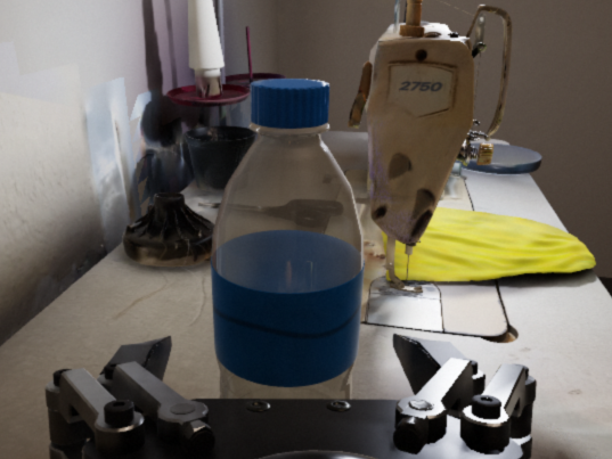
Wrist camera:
**Question:** How far into the scene is the clear water bottle at pixel (294, 338), counting from the camera? Answer in cm.
**Answer:** 22.3

**Question:** Find the distance between the black ribbed dome at pixel (152, 236) and the beige sewing machine at pixel (439, 87). Answer in cm.
**Answer:** 31.4

**Question:** From this vantage point, how far off is the spot at pixel (65, 410)? Answer in cm.
**Answer:** 14.2

